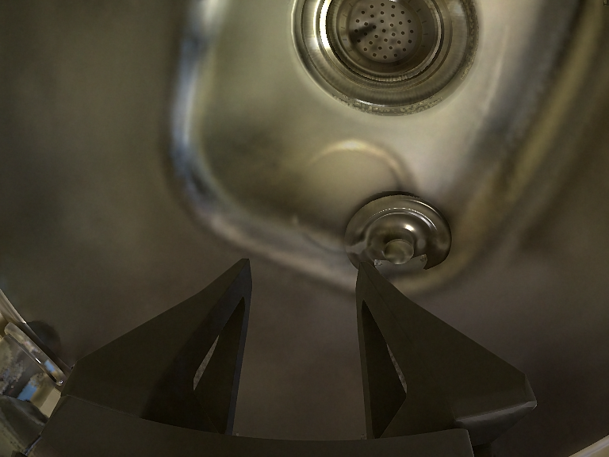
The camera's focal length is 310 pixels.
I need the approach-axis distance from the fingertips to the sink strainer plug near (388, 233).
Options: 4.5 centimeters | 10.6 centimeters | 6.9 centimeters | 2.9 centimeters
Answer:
10.6 centimeters
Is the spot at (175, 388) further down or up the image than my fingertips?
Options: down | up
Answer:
down
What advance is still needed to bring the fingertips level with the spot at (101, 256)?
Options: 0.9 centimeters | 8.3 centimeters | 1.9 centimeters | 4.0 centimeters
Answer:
4.0 centimeters
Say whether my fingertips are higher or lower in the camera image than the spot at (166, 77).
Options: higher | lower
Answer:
lower
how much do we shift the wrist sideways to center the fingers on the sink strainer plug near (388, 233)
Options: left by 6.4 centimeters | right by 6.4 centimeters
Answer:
right by 6.4 centimeters
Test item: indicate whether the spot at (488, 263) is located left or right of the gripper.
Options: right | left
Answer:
right
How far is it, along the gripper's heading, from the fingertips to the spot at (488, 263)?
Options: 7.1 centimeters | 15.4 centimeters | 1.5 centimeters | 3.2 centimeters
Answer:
7.1 centimeters
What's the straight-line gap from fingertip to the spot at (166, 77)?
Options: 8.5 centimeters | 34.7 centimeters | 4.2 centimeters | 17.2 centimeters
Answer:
17.2 centimeters
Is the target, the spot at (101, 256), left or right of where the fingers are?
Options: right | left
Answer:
left
